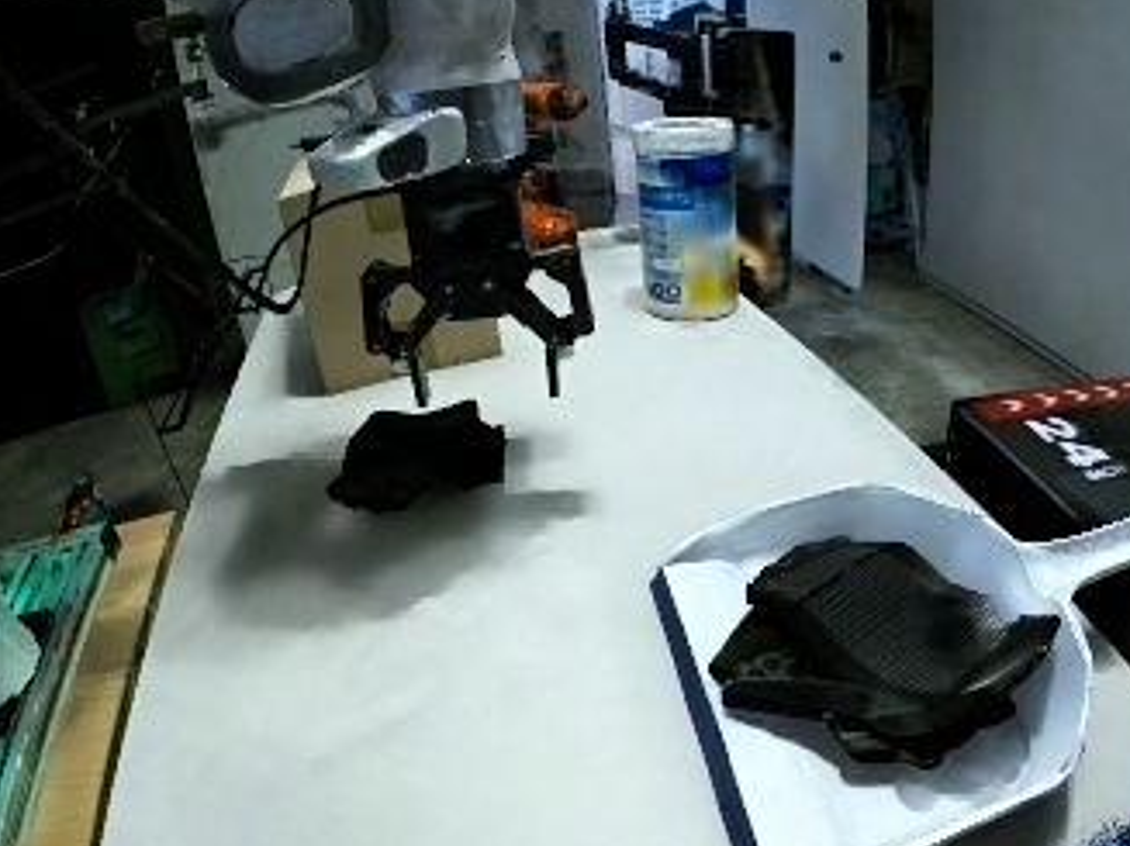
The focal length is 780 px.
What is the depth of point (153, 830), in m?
0.364
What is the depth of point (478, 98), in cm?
38.2
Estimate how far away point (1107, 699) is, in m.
0.366
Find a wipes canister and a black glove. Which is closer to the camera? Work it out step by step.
Wipes canister: pixel (685, 253), depth ≈ 77.4 cm
Black glove: pixel (437, 457), depth ≈ 60.0 cm
Depths: 60.0 < 77.4
Answer: black glove
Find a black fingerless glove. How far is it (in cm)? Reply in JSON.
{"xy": [931, 675], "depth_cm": 36.5}
